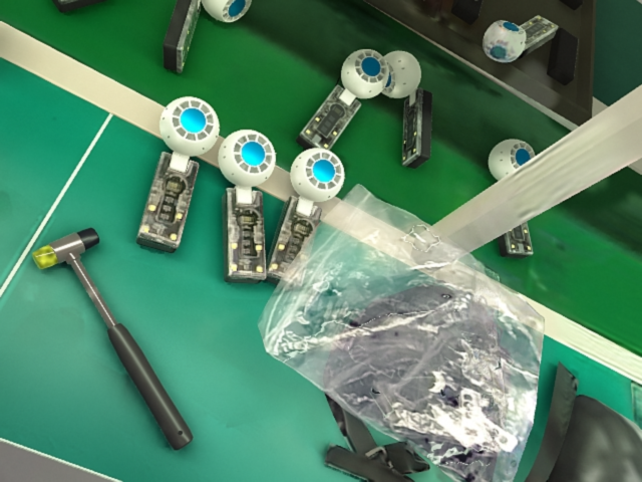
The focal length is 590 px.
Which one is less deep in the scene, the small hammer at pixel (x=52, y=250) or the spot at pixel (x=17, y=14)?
The small hammer at pixel (x=52, y=250)
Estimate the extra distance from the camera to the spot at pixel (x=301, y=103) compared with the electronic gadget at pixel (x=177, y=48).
10.6 centimeters
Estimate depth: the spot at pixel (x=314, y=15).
86.3 centimeters
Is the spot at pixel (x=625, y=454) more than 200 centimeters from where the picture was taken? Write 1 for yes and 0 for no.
0
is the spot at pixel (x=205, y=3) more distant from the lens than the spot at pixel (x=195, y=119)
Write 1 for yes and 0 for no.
1
